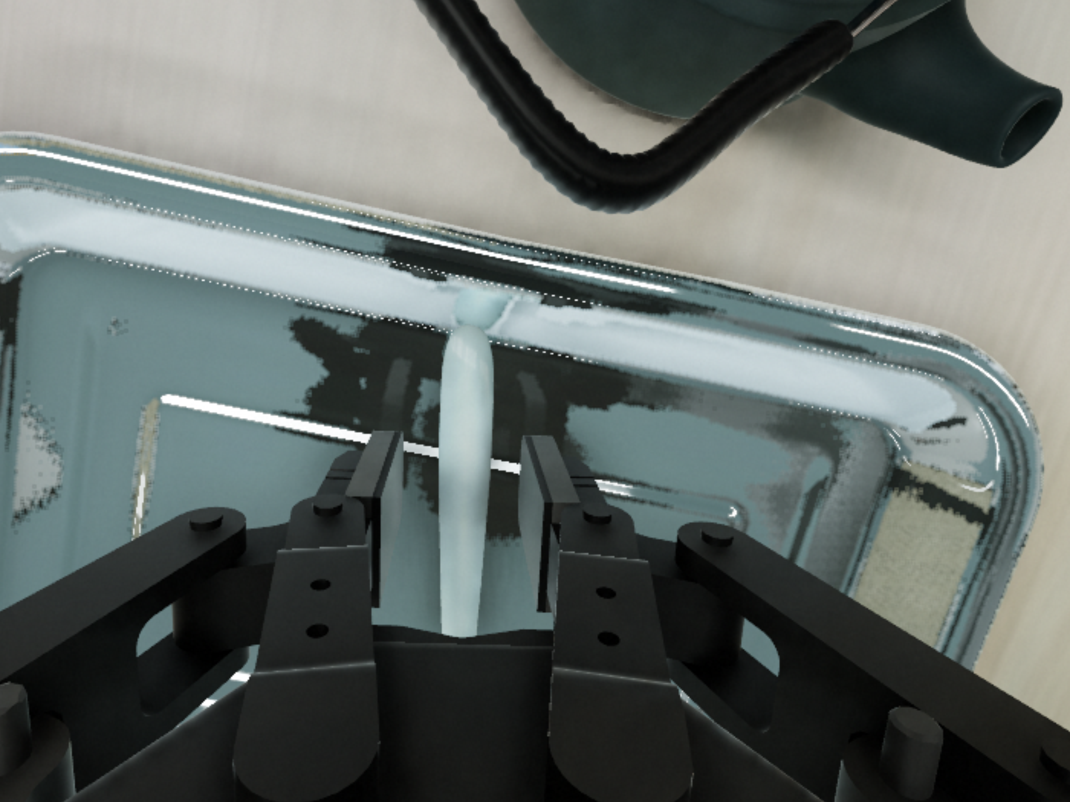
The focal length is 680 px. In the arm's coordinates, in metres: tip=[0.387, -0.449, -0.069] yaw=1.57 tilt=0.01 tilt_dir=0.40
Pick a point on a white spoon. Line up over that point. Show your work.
White spoon: at (474, 375)
Where the gripper would land: (461, 478)
Offset right in the image ≈ 0.003 m
Offset up in the image ≈ 0.024 m
Image right, in the arm's axes = (cos(yaw), sin(yaw)) = (cos(1.57), sin(1.57)) = (0.001, 1.000)
Image up, in the arm's axes = (-sin(yaw), cos(yaw)) = (-1.000, 0.001)
Move = offset right × image right + offset up × image up = 0.003 × (0.001, 1.000) + 0.024 × (-1.000, 0.001) = (-0.024, 0.003) m
Target = tip + move = (0.387, -0.449) + (-0.024, 0.003) = (0.363, -0.446) m
Distance to move = √((-0.024)² + 0.003²) = 0.024 m
Lined up before moving (within 0.02 m)? 0.024 ≥ 0.02, so no
